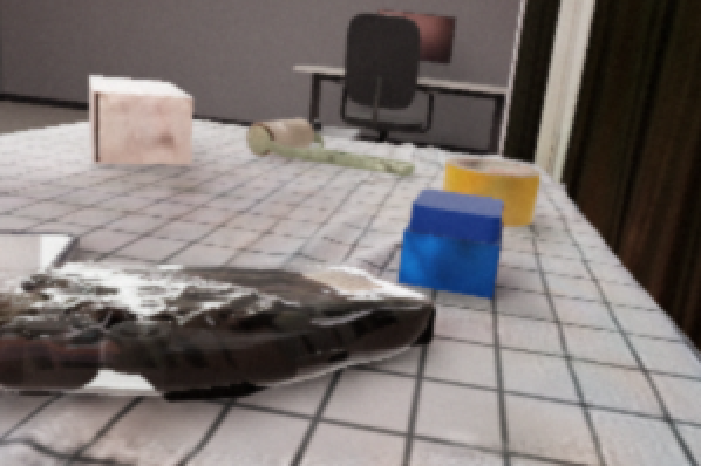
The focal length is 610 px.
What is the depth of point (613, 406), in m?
0.282
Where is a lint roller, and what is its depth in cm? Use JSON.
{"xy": [284, 132], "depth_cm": 79.6}
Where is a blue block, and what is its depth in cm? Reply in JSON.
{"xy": [470, 225], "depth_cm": 38.5}
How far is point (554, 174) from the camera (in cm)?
121.6
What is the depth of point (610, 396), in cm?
29.0
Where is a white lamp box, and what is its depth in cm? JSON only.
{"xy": [134, 125], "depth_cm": 65.2}
